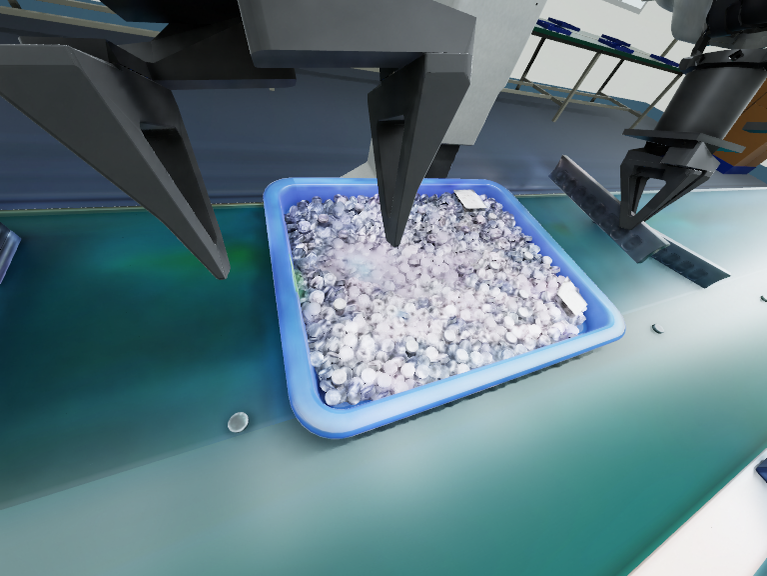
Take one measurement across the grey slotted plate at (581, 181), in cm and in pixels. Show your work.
Actual size ≈ 18.2 cm
Edges: (554, 168), (654, 253)
Size in pixels = √((654 - 554)² + (253 - 168)²) = 131 px
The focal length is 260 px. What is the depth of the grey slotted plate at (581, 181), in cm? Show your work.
Distance = focal length · actual size / size in pixels = 260 · 18.2 / 131 = 36.1 cm
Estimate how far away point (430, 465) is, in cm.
18.9
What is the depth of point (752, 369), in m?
0.322
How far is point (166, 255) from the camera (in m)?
0.242
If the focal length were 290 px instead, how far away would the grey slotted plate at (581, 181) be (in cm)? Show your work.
Distance = focal length · actual size / size in pixels = 290 · 18.2 / 131 = 40.3 cm
